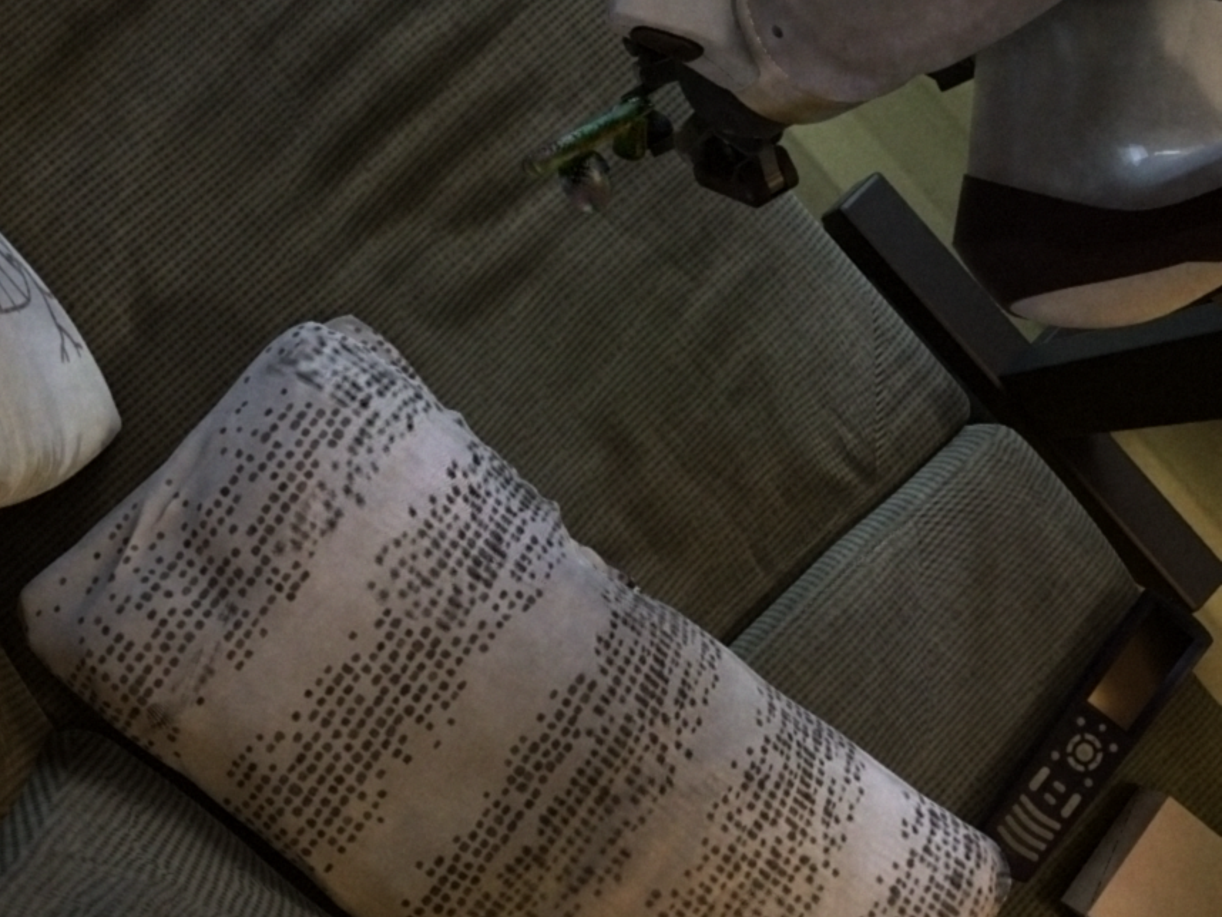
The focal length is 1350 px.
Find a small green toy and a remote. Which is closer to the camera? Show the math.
Small green toy: pixel (644, 124), depth: about 75.9 cm
Remote: pixel (1054, 759), depth: about 95.5 cm
Compare the depths: 75.9 < 95.5
Closer: small green toy
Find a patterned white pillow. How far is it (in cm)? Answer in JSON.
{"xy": [514, 711], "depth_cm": 76.1}
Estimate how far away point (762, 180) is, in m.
0.687
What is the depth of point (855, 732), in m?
0.964
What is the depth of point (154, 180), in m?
0.931
